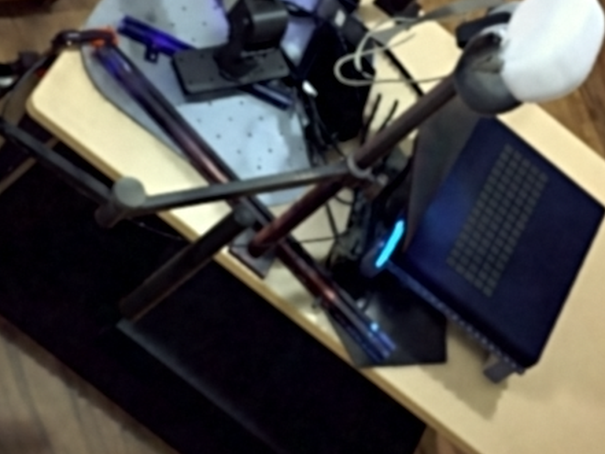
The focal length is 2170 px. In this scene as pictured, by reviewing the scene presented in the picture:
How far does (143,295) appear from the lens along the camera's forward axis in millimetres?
3151

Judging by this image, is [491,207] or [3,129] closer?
[3,129]

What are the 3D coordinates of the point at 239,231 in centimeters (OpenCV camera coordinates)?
(-8.6, 0.6, 295.0)

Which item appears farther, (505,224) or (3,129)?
(505,224)

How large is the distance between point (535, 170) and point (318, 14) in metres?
0.44

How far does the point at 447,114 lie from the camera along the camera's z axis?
3.30 m

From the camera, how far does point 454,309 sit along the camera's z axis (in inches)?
133.58

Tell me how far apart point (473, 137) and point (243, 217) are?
70.4 cm

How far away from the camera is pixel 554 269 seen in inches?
138.04

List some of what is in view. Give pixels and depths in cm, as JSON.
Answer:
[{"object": "laptop stand", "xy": [501, 368], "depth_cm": 344.4}]

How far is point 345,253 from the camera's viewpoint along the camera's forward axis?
11.268 ft

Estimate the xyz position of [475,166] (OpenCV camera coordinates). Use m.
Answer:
(0.279, -0.097, 3.509)

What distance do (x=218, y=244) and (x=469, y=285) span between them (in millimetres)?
560

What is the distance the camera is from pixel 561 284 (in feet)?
11.48

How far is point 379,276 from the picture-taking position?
345.0cm

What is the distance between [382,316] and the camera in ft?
11.22

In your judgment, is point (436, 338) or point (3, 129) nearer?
point (3, 129)
